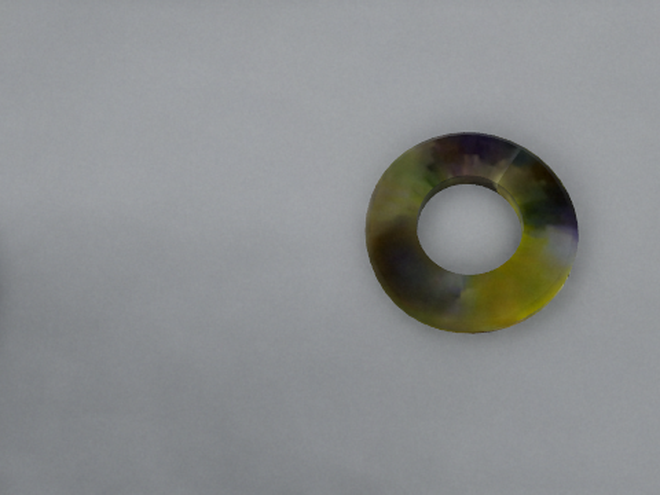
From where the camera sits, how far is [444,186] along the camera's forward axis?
0.511ft

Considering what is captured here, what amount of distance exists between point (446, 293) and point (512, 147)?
0.028 metres

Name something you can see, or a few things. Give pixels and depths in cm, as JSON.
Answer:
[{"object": "flat ring", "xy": [549, 237], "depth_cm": 14.6}]

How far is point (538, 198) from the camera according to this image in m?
0.148

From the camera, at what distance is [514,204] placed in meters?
0.151

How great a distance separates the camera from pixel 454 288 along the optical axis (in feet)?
0.483

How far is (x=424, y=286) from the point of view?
0.148 m

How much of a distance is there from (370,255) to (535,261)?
28 millimetres

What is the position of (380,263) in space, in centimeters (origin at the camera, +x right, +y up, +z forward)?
(0.9, -0.3, 15.1)

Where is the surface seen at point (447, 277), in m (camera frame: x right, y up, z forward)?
(0.020, -0.005, 0.148)

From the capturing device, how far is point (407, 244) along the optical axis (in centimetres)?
15.1

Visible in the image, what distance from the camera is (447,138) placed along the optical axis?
156mm

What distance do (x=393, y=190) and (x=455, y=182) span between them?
1.1cm

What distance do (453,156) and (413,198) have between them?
10 mm

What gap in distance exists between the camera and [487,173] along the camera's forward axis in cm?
15.2
